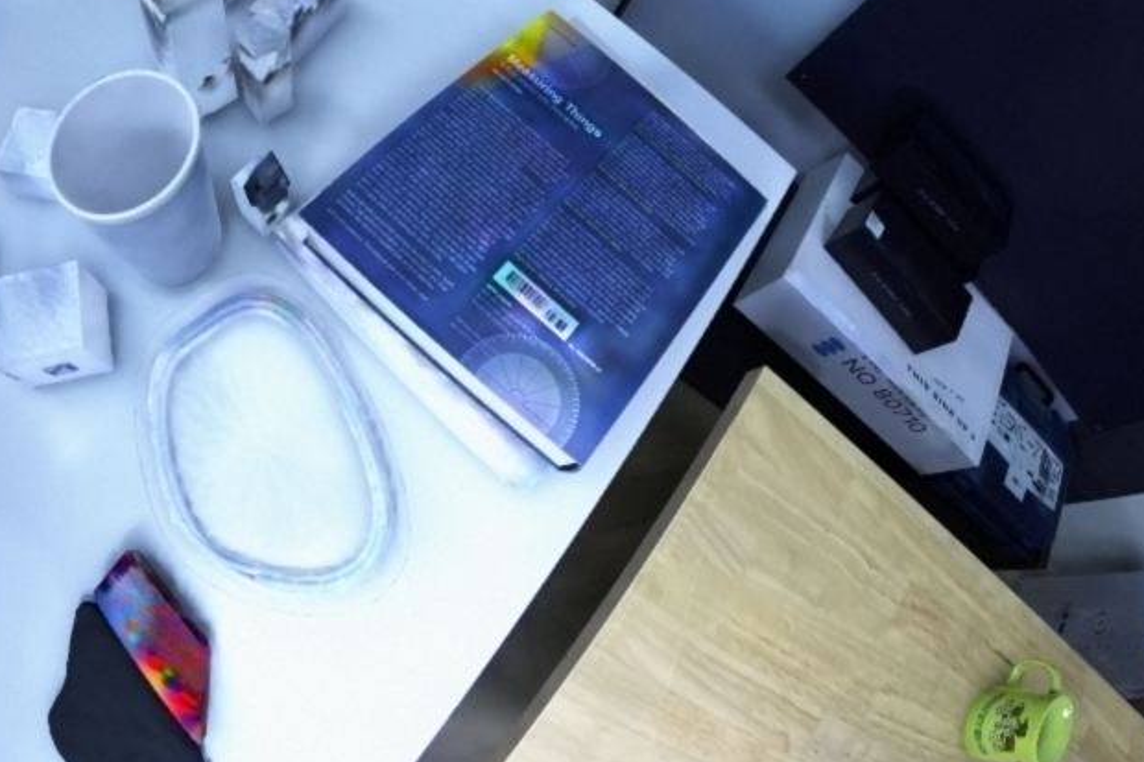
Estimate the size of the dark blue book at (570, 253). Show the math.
Physical span ≈ 21.1 cm
Endpoints: (413, 114), (671, 343)
Span in pixels = √((671 - 413)² + (343 - 114)²) = 345 px
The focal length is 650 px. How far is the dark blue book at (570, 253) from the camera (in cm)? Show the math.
Distance = focal length · physical span / span in pixels = 650 · 21.1 / 345 = 39.8 cm
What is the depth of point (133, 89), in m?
0.27
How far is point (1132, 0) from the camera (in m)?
0.51
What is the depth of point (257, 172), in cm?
34.2
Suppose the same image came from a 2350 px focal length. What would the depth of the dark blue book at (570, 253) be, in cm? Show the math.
Distance = focal length · physical span / span in pixels = 2350 · 21.1 / 345 = 143.7 cm
